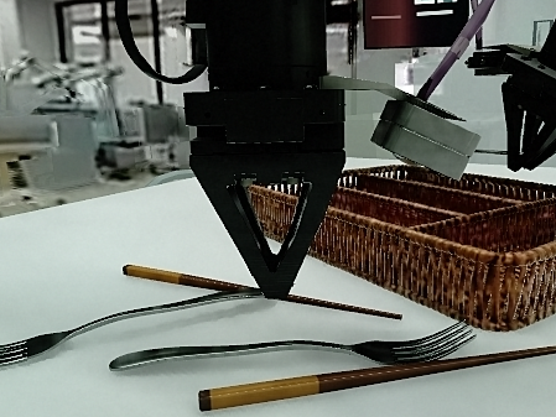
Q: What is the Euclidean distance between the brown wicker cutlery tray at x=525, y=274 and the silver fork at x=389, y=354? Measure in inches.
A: I'd say 4 in.
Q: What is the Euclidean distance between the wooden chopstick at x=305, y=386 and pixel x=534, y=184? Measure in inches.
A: I'd say 15 in.
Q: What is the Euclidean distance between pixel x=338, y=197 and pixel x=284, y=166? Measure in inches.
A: I'd say 13 in.
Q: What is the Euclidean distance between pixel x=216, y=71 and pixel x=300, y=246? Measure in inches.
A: I'd say 4 in.
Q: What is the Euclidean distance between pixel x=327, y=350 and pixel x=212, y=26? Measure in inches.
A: I'd say 7 in.
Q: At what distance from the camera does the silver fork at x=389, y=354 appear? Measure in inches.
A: 11 in, roughly.
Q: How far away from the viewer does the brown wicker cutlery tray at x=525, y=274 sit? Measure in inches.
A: I'd estimate 12 in.
